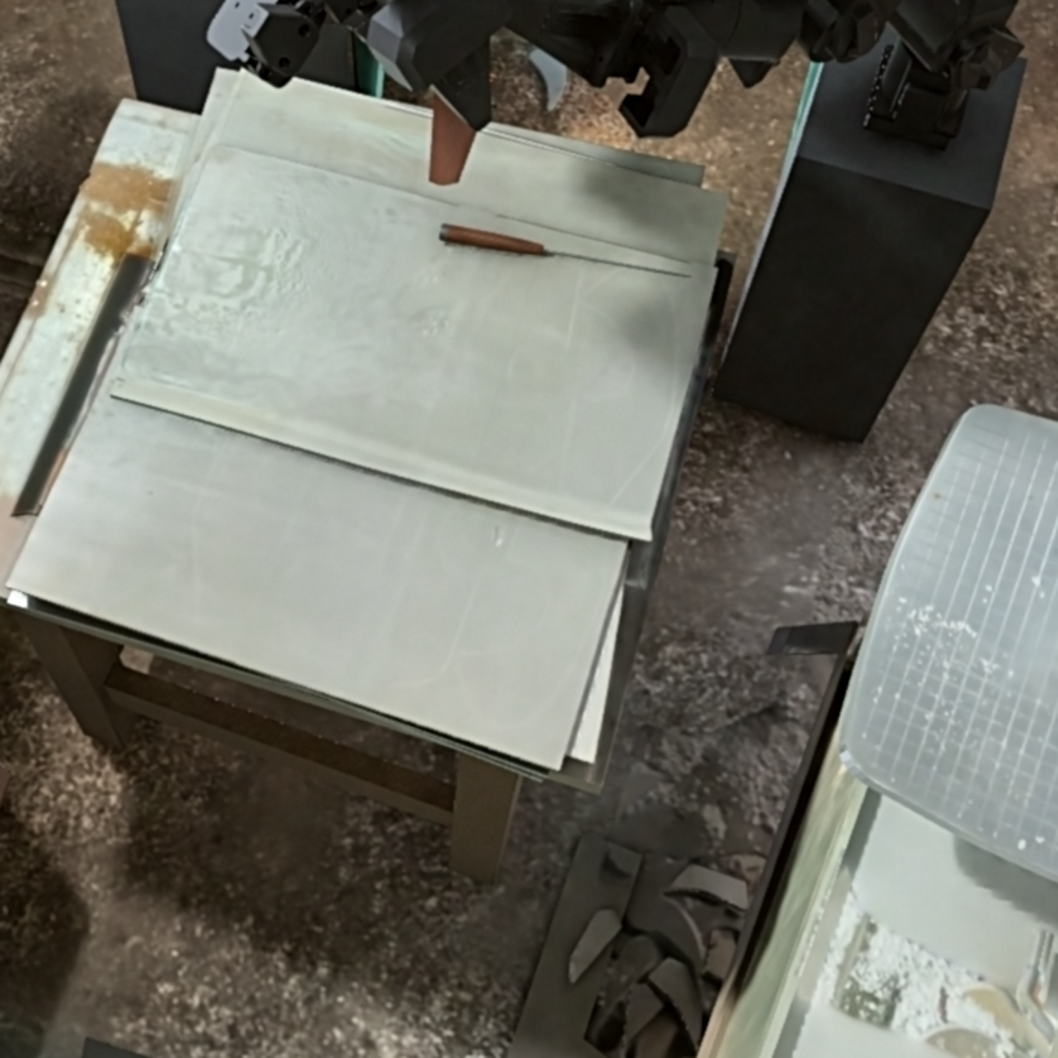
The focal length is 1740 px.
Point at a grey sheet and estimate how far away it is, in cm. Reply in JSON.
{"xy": [591, 408], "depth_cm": 109.8}
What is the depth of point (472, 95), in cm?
88.9
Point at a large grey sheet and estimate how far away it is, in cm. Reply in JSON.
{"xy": [421, 630], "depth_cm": 103.6}
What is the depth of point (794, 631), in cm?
140.5
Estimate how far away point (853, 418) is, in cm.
152.1
